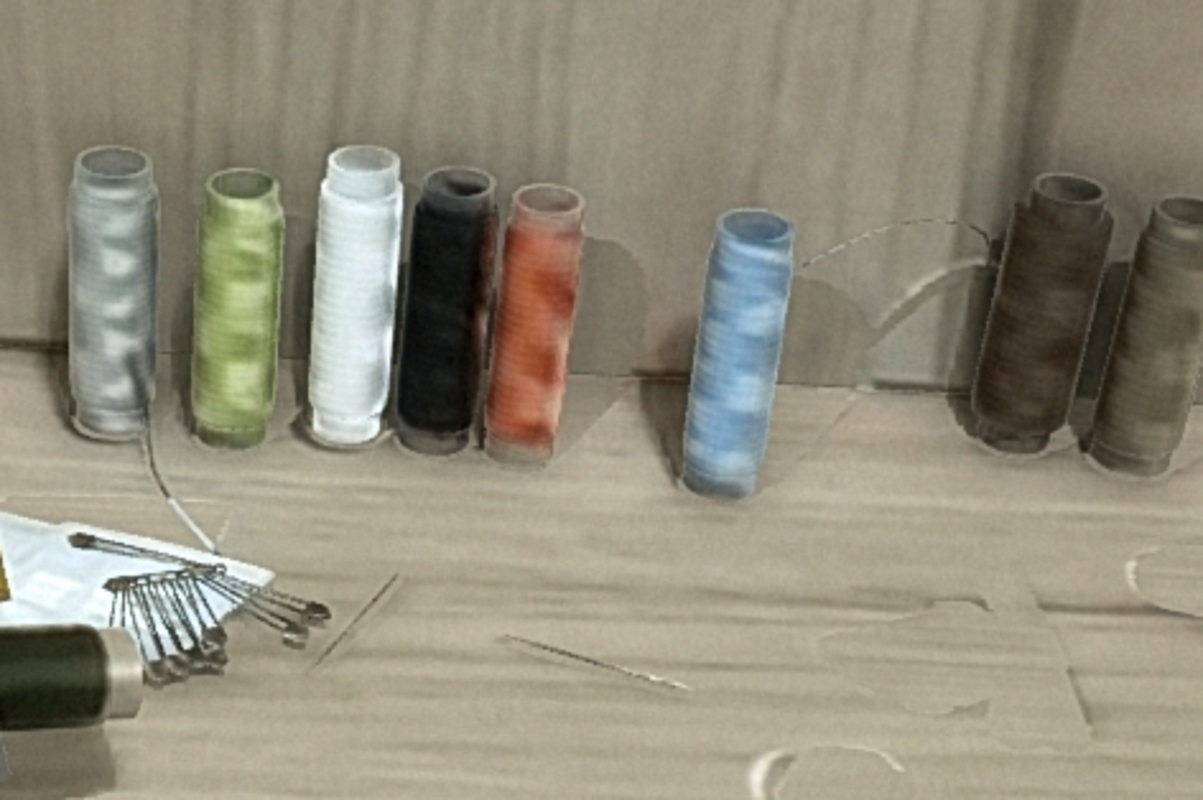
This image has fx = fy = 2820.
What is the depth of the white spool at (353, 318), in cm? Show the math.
Physical size ≈ 6.0 cm
Edges: (346, 443), (364, 145)
Apparent size = √((364 − 346)² + (443 − 145)²) = 299 px
Depth = focal length × physical size ÷ apparent size = 2820 × 6.0 ÷ 299 = 56.6 cm
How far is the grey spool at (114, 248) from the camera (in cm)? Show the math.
Physical size ≈ 5.8 cm
Edges: (114, 145), (114, 435)
Apparent size = 435 − 145 = 290 px
Depth = focal length × physical size ÷ apparent size = 2820 × 5.8 ÷ 290 = 56.4 cm
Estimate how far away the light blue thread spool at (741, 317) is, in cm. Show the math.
Physical size ≈ 5.7 cm
Edges: (716, 498), (757, 209)
Apparent size = √((757 − 716)² + (498 − 209)²) = 292 px
Depth = focal length × physical size ÷ apparent size = 2820 × 5.7 ÷ 292 = 55.0 cm
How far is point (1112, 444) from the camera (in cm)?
56.8
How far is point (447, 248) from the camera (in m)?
0.536
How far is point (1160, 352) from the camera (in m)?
0.553
